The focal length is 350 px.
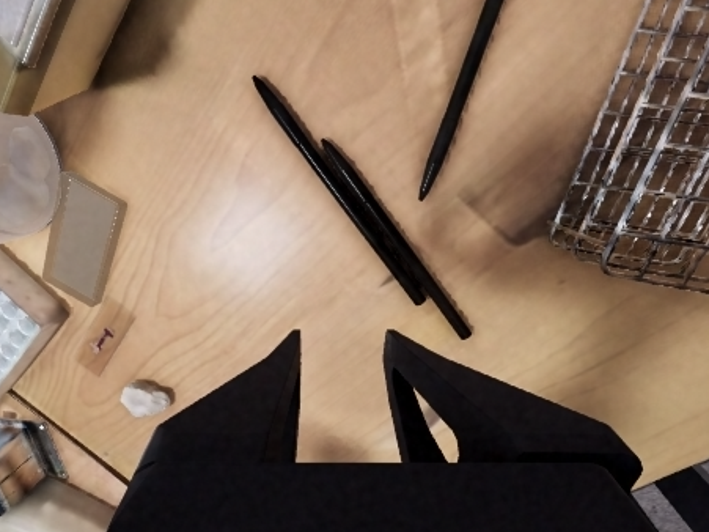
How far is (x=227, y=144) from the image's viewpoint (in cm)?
20.4

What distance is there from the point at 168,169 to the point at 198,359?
0.443ft

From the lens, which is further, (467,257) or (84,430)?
(84,430)

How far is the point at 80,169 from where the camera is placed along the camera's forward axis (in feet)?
0.693

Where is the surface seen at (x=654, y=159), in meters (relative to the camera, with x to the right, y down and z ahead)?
(0.101, -0.035, 0.145)

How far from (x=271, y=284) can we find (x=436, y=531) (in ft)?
0.643

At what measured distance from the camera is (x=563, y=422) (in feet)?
0.204

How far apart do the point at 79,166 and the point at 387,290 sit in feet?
0.696

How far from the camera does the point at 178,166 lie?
0.208 meters

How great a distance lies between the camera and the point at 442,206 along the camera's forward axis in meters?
0.208

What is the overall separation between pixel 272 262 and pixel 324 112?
0.090m

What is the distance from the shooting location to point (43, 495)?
272 mm

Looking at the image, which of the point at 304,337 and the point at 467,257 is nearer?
the point at 467,257

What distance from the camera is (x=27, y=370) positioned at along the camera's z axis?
0.855 feet

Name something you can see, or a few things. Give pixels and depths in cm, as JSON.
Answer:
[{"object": "black pen", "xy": [338, 162], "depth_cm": 19.8}]

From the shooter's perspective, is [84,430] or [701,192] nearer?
[701,192]

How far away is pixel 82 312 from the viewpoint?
24.1 centimetres

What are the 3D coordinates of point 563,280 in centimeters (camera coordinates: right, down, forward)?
(11.1, 1.2, 21.6)
